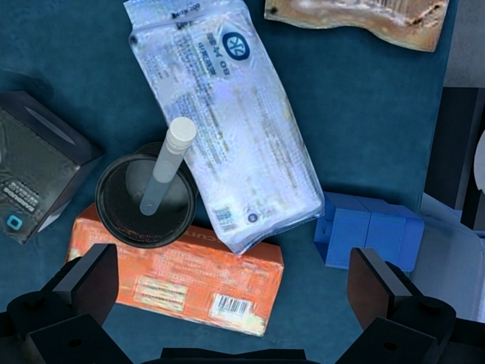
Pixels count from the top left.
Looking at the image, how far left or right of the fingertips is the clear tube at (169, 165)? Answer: Estimate: 5.1 cm to the left.
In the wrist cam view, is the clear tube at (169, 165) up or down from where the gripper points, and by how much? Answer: Looks like 0.5 cm up.
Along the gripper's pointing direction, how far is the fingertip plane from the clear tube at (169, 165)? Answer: 16.5 cm.
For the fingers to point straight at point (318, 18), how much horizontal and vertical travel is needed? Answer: Translate 8.4 cm to the right and 13.1 cm up.
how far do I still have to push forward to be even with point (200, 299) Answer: 24.5 cm.
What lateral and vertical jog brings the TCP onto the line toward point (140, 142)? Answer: 10.5 cm to the left and 0.4 cm up, roughly.
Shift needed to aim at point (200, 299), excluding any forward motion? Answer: Move 3.8 cm to the left and 15.8 cm down.
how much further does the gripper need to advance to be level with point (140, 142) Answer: 29.7 cm more.
